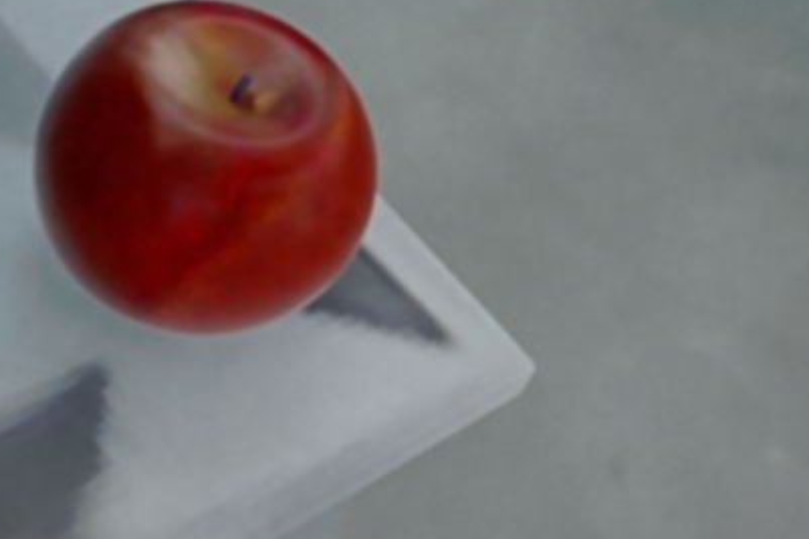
Q1. How wide should I open the fingers to get around the red apple?
A1. 8.1 centimetres

Q2. Find the depth of the red apple.
A2. 36.3 centimetres

